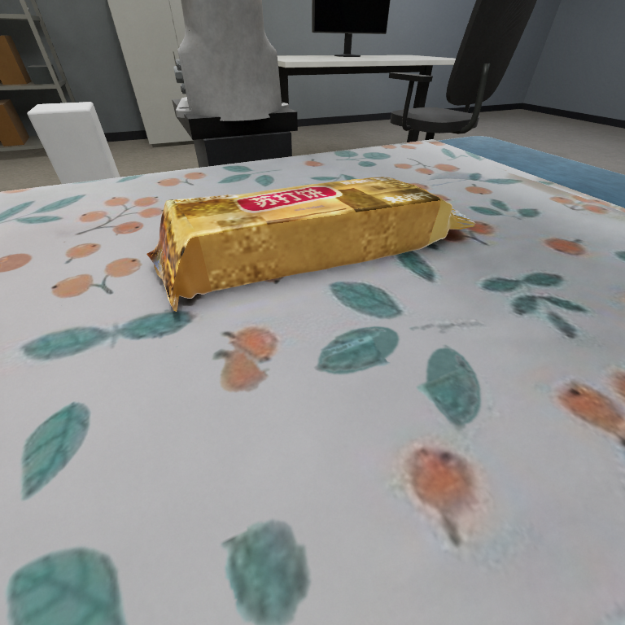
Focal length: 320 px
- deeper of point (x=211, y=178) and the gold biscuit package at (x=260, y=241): Point (x=211, y=178).
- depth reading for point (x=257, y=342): 6.3 inches.
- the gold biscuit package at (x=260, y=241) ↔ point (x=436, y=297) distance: 4.3 inches.
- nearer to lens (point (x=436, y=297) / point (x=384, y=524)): Point (x=384, y=524).
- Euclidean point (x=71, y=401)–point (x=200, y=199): 5.2 inches.
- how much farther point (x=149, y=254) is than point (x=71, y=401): 2.8 inches.
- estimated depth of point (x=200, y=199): 8.0 inches.
